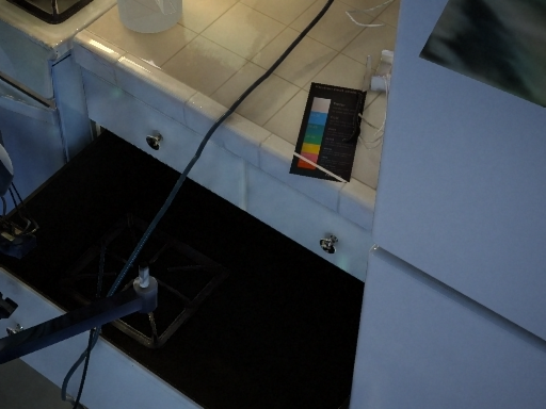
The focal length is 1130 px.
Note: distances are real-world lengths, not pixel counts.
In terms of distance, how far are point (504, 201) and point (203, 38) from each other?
925mm

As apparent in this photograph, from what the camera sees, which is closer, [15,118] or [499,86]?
[499,86]

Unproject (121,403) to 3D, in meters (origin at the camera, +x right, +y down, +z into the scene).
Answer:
(-0.264, 0.345, 1.967)

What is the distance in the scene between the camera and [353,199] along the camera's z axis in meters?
1.784

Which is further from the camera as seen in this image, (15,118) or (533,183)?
(15,118)

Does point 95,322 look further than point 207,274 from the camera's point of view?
No

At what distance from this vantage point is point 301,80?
1.945 meters

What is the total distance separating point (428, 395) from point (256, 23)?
79.8 cm

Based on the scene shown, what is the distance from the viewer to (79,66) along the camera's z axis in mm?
2075

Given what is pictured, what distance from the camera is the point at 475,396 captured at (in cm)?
148.3

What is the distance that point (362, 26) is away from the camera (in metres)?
2.035

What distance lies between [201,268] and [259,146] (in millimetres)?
468

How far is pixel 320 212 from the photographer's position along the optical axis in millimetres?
1870

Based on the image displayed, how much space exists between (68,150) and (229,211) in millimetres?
356

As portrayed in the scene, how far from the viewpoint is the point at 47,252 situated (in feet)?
7.254

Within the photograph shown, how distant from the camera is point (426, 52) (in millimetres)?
1144

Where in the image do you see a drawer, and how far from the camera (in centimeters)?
(296, 207), 190.3 centimeters

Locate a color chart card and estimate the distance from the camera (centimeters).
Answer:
(319, 140), 185.4 centimeters

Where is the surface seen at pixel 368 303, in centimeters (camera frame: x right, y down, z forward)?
(12.6, 13.1, 150.1)
